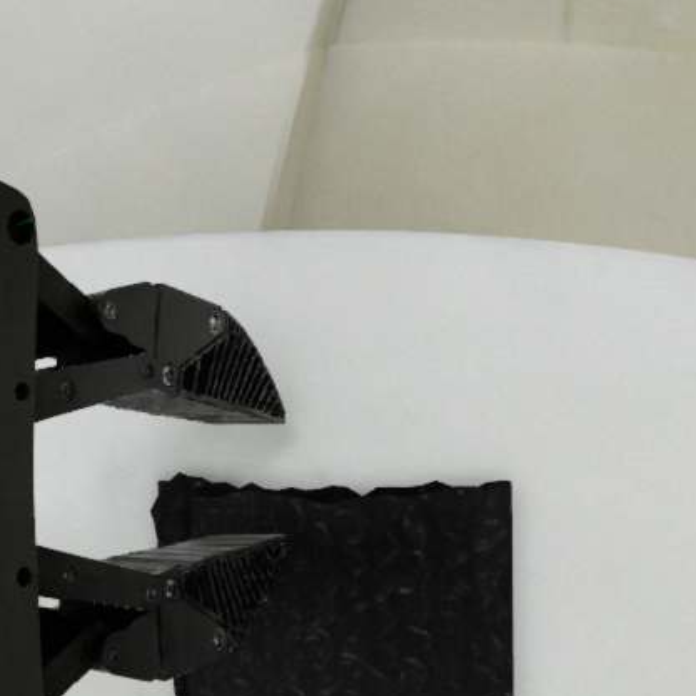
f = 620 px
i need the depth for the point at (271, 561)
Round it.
7 inches, roughly.

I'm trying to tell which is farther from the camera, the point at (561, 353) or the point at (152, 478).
Farther: the point at (152, 478)

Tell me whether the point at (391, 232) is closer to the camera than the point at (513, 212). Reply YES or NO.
YES.

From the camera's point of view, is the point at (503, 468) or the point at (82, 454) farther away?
The more distant is the point at (82, 454).

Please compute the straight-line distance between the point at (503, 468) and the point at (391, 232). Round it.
It comes to 4 inches.

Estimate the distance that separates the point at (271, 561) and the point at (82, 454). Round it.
Around 5 inches, point to point.

